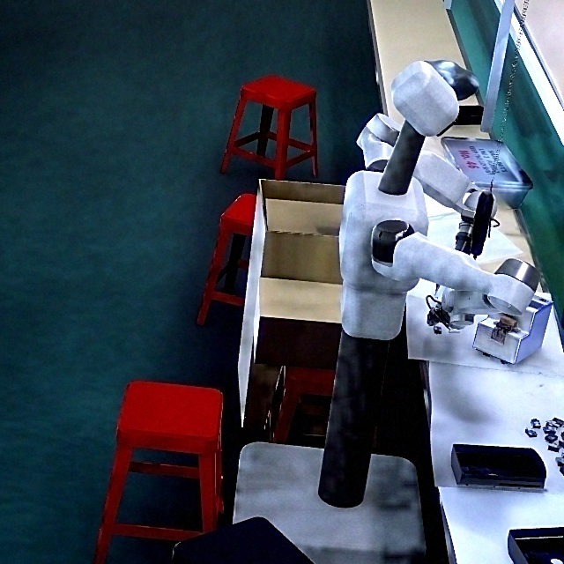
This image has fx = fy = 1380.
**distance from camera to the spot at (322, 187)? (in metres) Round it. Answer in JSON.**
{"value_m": 4.7}

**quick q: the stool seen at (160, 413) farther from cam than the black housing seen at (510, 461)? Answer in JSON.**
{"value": true}

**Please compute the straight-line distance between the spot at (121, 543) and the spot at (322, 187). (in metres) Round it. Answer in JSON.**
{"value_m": 1.4}

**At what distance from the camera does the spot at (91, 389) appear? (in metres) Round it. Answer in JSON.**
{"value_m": 4.7}

